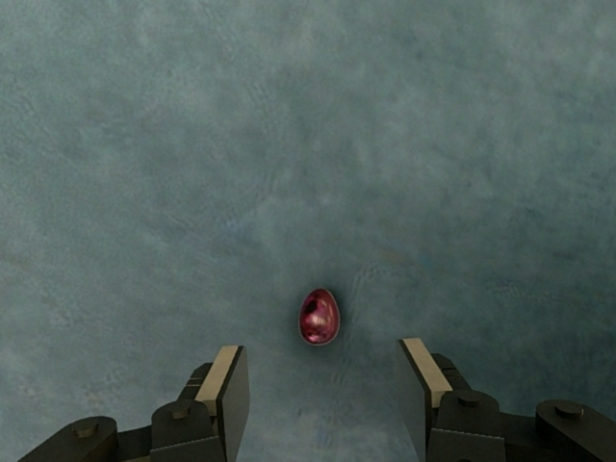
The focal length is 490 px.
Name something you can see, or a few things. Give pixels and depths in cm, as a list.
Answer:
- shiny red ovoid [318, 310]: 19.3 cm

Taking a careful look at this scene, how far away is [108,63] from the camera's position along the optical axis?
194mm

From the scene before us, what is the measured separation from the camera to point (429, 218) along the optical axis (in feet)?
0.665

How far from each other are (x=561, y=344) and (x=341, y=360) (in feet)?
0.308

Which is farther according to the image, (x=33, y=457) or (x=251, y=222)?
(x=251, y=222)

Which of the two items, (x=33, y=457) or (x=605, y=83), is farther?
(x=605, y=83)

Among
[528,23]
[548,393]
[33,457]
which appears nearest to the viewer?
[33,457]

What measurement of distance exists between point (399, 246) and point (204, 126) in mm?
94

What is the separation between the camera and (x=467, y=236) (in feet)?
0.669

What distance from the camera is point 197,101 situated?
0.644 feet

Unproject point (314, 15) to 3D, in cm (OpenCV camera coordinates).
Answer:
(0.2, -8.4, 19.1)

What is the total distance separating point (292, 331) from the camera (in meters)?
0.210

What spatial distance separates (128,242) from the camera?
0.673 feet

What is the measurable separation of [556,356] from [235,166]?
0.158m

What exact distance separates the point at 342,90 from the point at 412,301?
92 mm

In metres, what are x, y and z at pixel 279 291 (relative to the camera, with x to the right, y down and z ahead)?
(-0.012, 0.026, 0.208)

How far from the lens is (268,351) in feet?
0.695

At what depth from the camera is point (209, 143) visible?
0.652 feet
